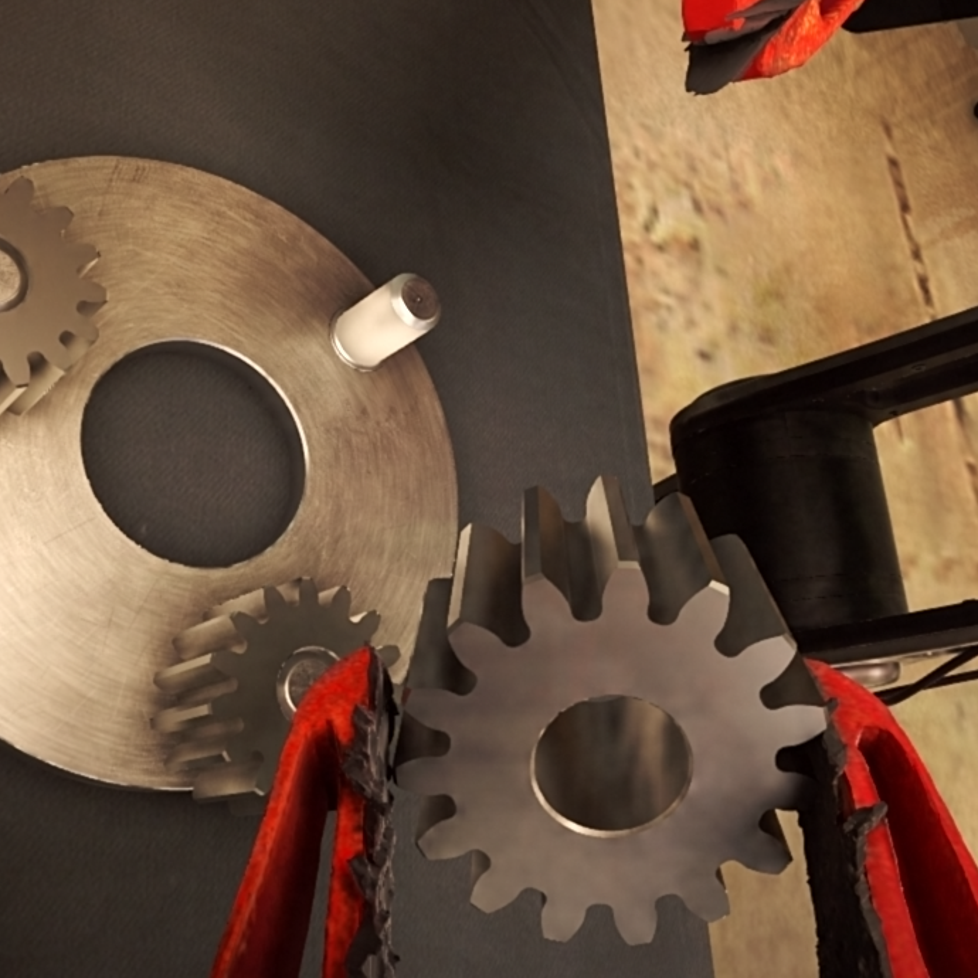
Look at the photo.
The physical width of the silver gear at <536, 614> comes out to 4.1 cm.
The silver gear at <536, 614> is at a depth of 9.9 cm.
